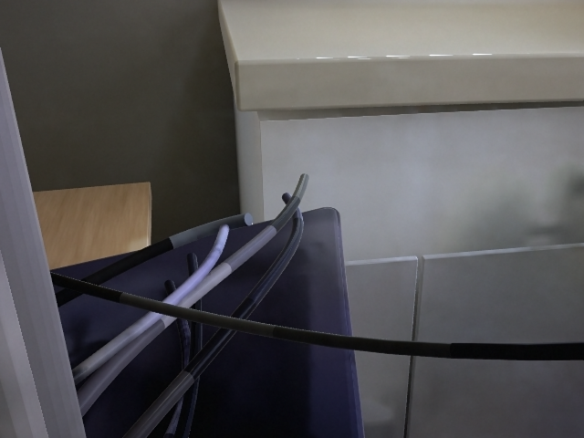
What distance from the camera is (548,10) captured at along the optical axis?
1225 millimetres

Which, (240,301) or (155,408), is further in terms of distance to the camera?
(240,301)

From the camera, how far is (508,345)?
14.3 centimetres

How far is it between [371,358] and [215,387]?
62.4 centimetres

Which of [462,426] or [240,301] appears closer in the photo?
[240,301]

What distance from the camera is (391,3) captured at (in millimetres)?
1411

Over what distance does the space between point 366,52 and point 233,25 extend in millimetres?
370

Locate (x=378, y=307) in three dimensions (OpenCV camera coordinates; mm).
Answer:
(133, 138, 926)

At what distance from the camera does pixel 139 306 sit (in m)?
0.211

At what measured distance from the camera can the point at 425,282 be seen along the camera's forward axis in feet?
3.012

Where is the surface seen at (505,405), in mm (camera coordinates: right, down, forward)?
(375, 327, 1049)

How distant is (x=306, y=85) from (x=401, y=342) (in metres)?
0.619

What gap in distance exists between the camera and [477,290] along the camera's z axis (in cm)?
93.7

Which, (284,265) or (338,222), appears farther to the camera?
(338,222)

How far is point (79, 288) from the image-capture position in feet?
0.707

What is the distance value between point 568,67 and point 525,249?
0.280 m

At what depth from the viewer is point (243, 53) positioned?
778mm
